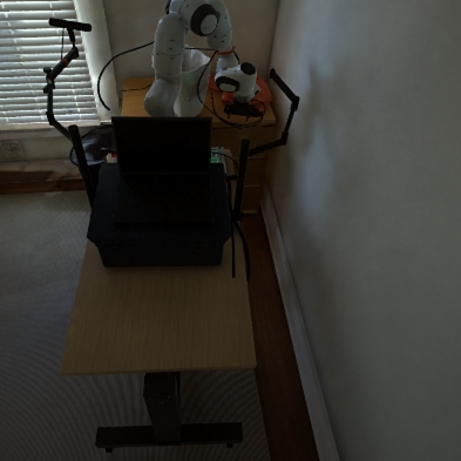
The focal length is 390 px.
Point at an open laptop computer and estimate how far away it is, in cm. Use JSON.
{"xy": [181, 195], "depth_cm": 145.0}
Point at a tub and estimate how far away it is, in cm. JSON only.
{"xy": [127, 252], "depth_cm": 140.3}
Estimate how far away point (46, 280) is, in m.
2.267
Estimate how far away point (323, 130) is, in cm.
159.6
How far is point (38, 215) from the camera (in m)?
2.594
